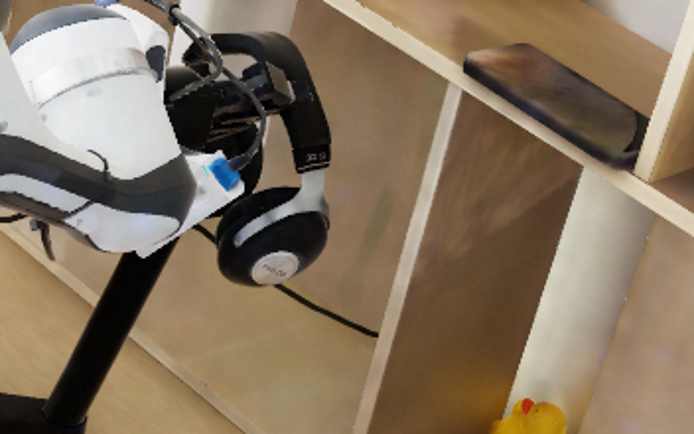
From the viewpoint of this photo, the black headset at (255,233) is 1.74 m away.
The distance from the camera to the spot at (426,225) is 1.80 m.
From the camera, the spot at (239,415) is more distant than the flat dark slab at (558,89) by 0.35 m.
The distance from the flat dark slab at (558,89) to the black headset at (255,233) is 0.29 m.
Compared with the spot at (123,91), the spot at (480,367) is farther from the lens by 0.56 m.
